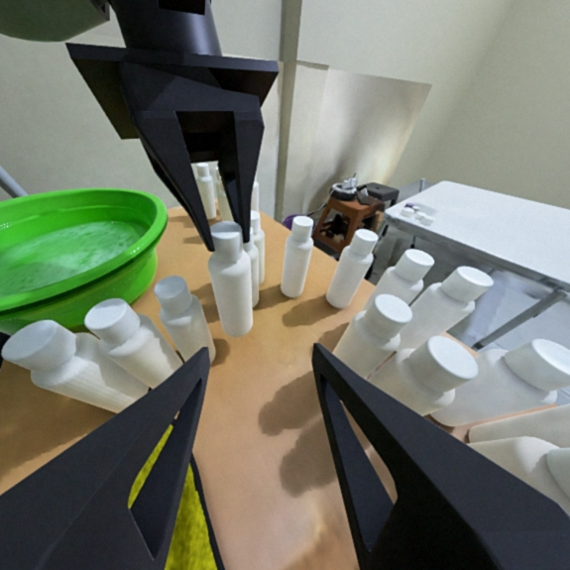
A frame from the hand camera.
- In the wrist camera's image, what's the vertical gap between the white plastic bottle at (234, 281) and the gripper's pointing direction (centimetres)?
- Up 1.7 cm.
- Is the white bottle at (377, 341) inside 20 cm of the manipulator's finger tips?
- Yes.
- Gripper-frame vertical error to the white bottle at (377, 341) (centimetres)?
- Down 2.5 cm.
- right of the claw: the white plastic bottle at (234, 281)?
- No.
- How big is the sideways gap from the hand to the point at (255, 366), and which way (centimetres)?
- Left 0.7 cm.
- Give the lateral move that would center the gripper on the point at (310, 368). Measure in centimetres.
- Right 6.1 cm.
